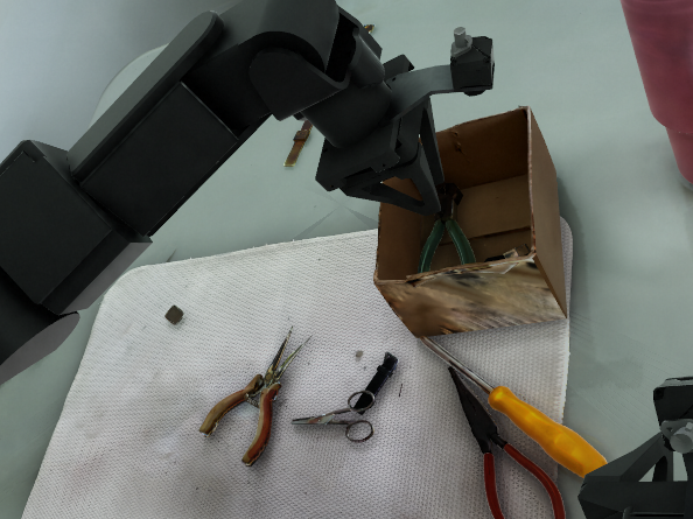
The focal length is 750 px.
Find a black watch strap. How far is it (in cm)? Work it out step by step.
Pixel: (391, 365)
Edge pixels: (373, 392), (393, 355)
Size in the image = sqrt((393 - 373)^2 + (392 - 355)^2) = 42 px
True size: about 3.8 cm
Depth = focal length * true size / size in the image = 750 * 3.8 / 42 = 67.9 cm
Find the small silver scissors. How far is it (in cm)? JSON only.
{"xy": [327, 418], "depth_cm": 68.9}
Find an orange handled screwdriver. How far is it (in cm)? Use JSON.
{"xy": [517, 412], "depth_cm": 57.6}
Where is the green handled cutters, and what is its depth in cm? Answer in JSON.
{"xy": [453, 193], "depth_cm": 72.1}
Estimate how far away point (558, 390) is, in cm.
58.9
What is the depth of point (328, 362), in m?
0.729
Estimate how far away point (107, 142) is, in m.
0.515
